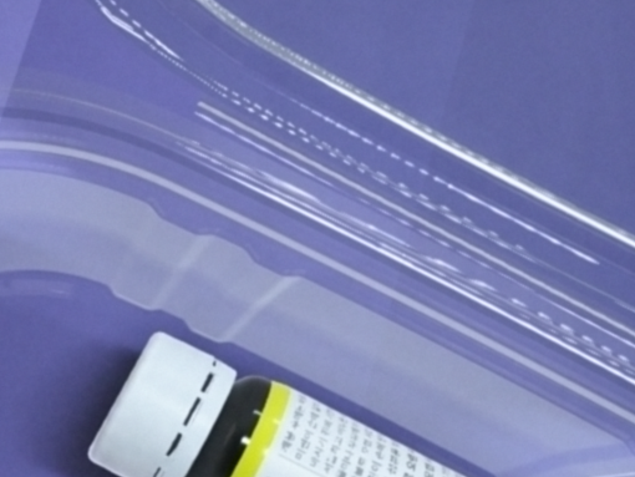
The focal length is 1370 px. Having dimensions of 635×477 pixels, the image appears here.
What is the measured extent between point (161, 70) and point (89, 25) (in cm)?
1.4

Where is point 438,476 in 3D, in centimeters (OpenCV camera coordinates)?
(1.8, 3.6, 20.5)

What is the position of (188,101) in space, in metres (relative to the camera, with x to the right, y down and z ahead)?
(-0.021, -0.022, 0.226)

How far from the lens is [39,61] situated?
0.223 meters

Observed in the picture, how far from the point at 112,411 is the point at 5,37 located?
6.6 cm

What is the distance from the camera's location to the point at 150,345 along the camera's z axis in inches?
7.89

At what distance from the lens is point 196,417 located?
0.197 meters

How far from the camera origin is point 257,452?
0.644 ft

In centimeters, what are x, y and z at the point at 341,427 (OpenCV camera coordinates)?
(0.4, 2.8, 20.3)

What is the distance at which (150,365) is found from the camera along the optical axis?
19.8 cm

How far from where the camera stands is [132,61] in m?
0.225

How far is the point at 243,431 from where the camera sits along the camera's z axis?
197 millimetres

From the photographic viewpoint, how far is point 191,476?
20.0 cm

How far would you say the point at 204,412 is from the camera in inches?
7.76
